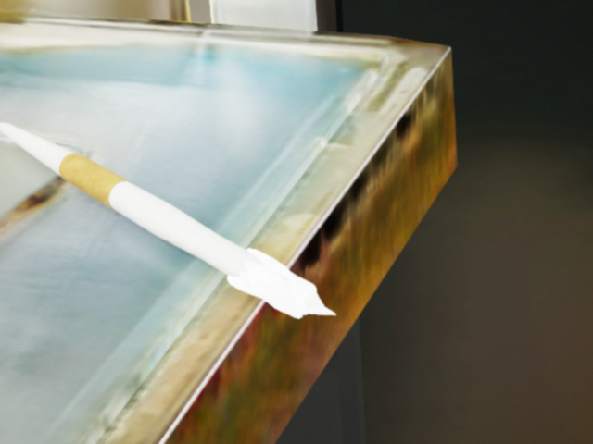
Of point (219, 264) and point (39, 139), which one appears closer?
point (219, 264)

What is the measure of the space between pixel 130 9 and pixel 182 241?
209 millimetres

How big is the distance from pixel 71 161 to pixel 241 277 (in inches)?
3.17

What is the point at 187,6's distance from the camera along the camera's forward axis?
79.6 cm

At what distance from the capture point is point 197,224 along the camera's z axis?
1.881ft

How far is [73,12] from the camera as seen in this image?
758 mm

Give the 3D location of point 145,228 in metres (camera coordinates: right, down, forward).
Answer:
(-0.038, 0.002, 0.586)

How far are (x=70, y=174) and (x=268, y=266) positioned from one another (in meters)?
0.084

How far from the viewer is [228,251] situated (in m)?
0.560

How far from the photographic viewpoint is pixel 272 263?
1.808 ft

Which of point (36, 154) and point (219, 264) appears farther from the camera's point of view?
point (36, 154)

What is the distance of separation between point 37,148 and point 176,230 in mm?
69

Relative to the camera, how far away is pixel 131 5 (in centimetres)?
76.6

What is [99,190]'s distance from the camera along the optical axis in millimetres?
601

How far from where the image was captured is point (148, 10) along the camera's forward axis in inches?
30.37

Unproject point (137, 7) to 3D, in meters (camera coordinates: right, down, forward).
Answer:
(-0.052, -0.070, 0.768)

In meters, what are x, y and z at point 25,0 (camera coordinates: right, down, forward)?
(-0.087, -0.072, 0.755)

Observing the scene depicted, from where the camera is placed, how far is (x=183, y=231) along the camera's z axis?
57.3cm

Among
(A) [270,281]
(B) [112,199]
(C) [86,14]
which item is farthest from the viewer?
(C) [86,14]

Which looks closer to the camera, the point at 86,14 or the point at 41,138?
the point at 41,138

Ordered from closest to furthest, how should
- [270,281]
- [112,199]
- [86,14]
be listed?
[270,281] < [112,199] < [86,14]
